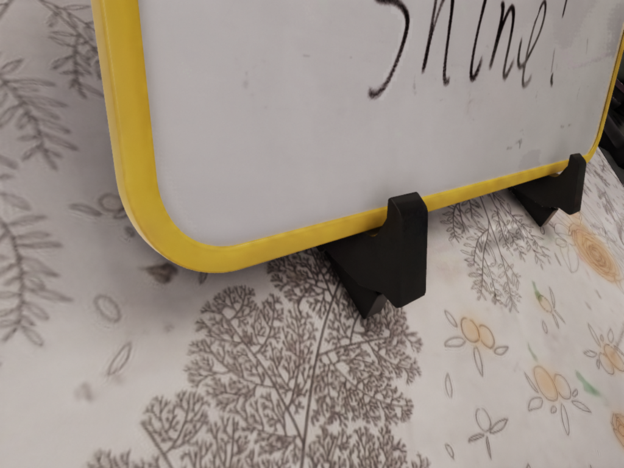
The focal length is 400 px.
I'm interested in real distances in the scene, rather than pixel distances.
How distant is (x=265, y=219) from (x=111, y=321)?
0.138 ft

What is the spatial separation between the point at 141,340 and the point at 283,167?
2.02 inches

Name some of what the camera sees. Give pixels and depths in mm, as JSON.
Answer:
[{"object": "whiteboard stand", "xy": [393, 249], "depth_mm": 107}]

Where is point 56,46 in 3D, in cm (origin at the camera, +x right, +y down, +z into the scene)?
(-8.2, -6.1, 12.8)

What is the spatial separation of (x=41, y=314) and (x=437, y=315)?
119 millimetres

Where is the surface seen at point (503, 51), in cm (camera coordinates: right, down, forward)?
(7.0, -6.7, 14.5)

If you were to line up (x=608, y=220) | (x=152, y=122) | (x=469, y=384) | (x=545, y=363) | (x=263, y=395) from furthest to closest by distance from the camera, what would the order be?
(x=608, y=220), (x=545, y=363), (x=469, y=384), (x=263, y=395), (x=152, y=122)

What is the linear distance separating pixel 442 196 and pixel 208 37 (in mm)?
97

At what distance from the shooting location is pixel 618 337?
195 mm

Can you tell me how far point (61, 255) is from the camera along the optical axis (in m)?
0.093

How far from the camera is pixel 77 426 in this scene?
0.253 feet

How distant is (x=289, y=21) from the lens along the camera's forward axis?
0.081 metres

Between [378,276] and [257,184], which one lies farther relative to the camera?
[378,276]

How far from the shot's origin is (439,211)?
0.181 m

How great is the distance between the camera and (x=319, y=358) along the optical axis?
11.0 cm

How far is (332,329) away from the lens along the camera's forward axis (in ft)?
0.386

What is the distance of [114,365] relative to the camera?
0.282ft

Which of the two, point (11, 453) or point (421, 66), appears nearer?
point (11, 453)
